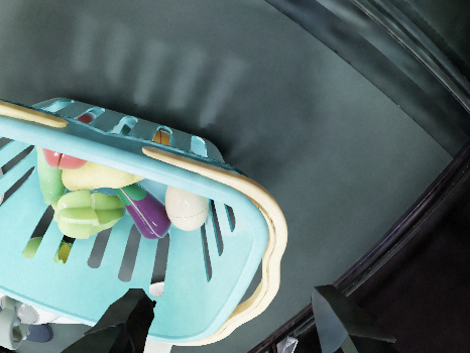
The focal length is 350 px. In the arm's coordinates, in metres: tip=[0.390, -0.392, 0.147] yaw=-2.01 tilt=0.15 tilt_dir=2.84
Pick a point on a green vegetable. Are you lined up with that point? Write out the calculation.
Green vegetable: pixel (76, 219)
Going straight down, the gripper lands at: (228, 195)
Error right in the image ~ -0.137 m
Error up in the image ~ -0.073 m
Image right, in the arm's axes = (cos(yaw), sin(yaw)) = (cos(-2.01), sin(-2.01)) = (-0.425, -0.905)
Image up, in the arm's axes = (-sin(yaw), cos(yaw)) = (0.905, -0.425)
Move = error right * image right + error up * image up = -0.137 * (-0.425, -0.905) + (-0.073) * (0.905, -0.425) = (-0.008, 0.155) m
Goal = tip + move = (0.390, -0.392) + (-0.008, 0.155) = (0.382, -0.237) m
Distance to move = sqrt((-0.008)**2 + 0.155**2) = 0.155 m
Lined up (within 0.02 m)? 0.155 >= 0.02, so no
